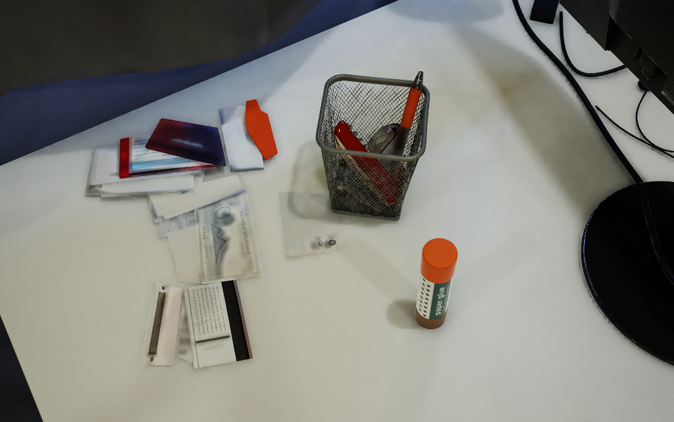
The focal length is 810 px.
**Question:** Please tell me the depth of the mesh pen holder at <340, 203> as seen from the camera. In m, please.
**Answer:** 0.804

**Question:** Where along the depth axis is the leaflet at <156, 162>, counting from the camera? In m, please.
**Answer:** 0.828

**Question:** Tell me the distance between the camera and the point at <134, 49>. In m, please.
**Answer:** 0.729

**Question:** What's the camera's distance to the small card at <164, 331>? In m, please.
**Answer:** 0.723

